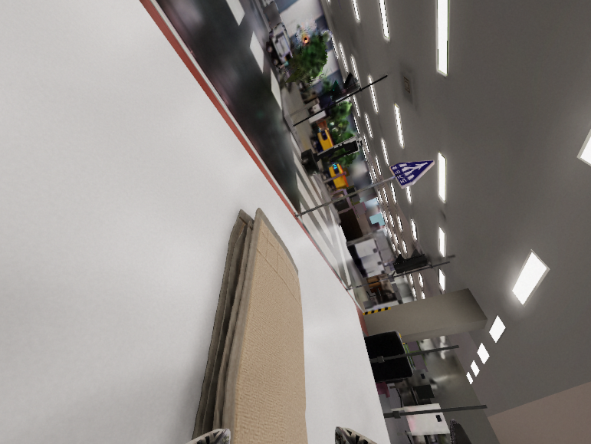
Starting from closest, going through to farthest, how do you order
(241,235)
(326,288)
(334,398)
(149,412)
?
(149,412)
(241,235)
(334,398)
(326,288)

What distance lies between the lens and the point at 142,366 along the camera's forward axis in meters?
0.129

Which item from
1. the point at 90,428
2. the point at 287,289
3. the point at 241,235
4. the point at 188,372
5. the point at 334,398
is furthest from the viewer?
the point at 334,398

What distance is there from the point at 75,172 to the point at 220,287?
139 mm

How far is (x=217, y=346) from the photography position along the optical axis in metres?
0.181

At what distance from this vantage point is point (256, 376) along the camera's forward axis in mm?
185

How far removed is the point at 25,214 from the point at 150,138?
0.405 feet

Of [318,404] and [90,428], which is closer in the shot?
[90,428]

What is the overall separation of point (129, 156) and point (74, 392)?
0.514 ft

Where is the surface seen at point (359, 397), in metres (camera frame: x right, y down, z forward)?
(0.143, 0.415, 0.526)

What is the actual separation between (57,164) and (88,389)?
0.404 feet

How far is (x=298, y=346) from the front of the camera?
29.1 cm

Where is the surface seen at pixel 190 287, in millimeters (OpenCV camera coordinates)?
(-90, 55, 186)

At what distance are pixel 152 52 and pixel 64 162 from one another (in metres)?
0.198

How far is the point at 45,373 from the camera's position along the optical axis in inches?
3.63

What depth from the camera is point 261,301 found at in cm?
23.4

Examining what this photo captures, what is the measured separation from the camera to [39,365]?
9.2 cm

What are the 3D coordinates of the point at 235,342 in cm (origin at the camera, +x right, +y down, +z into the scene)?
(-5.0, 9.7, 17.6)

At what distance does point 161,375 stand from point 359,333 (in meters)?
0.807

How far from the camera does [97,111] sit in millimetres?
170

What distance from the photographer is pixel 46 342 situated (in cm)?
9.7

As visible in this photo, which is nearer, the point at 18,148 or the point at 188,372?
the point at 18,148

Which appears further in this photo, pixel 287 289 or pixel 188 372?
pixel 287 289
